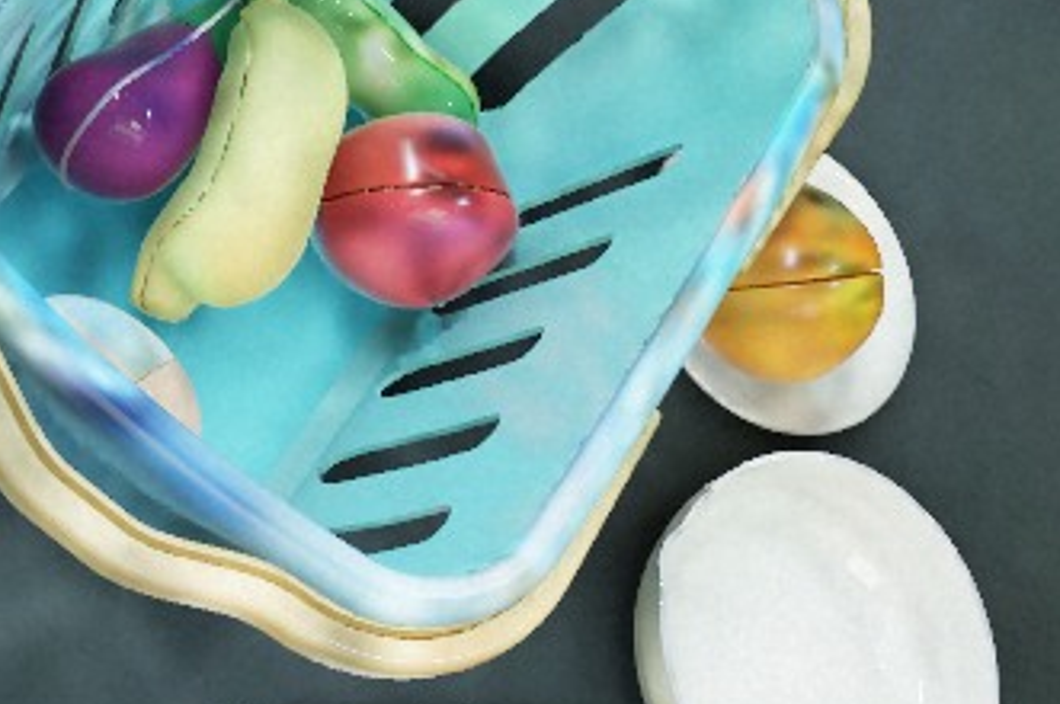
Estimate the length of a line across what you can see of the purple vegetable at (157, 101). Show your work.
True span ≈ 3.7 cm
Edge pixels: (126, 38), (188, 165)
Span in pixels = √((188 − 126)² + (165 − 38)²) = 141 px
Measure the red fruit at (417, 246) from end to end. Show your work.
True span ≈ 5.3 cm
Edge pixels: (314, 246), (512, 246)
Span in pixels = 512 − 314 = 198 px
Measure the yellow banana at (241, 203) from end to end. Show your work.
True span ≈ 8.1 cm
Edge pixels: (197, 307), (318, 22)
Span in pixels = √((318 − 197)² + (307 − 22)²) = 310 px
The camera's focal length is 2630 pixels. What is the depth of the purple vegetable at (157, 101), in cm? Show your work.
Distance from the camera = focal length × true span / span in pixels = 2630 × 3.7 / 141 = 69.0 cm
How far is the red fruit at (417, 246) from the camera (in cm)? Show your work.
Distance from the camera = focal length × true span / span in pixels = 2630 × 5.3 / 198 = 70.4 cm
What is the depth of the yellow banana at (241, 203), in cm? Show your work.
Distance from the camera = focal length × true span / span in pixels = 2630 × 8.1 / 310 = 68.7 cm
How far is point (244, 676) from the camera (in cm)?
67.5
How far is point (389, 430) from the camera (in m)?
0.688
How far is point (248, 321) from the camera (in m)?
0.708
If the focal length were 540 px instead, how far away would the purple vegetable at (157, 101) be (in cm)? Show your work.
Distance from the camera = focal length × true span / span in pixels = 540 × 3.7 / 141 = 14.2 cm
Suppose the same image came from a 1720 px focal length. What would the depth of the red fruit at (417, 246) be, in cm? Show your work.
Distance from the camera = focal length × true span / span in pixels = 1720 × 5.3 / 198 = 46.0 cm
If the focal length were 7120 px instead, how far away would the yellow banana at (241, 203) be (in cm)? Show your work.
Distance from the camera = focal length × true span / span in pixels = 7120 × 8.1 / 310 = 186.0 cm
